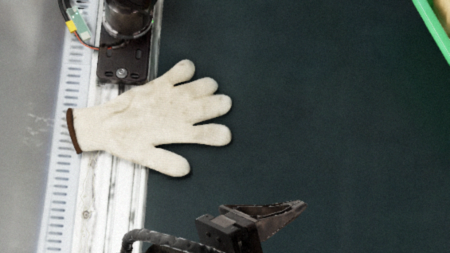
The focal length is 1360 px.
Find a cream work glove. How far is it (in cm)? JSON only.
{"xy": [157, 101], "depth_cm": 184.3}
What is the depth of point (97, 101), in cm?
185.2
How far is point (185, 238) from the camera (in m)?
1.777
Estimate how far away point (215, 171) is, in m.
1.819
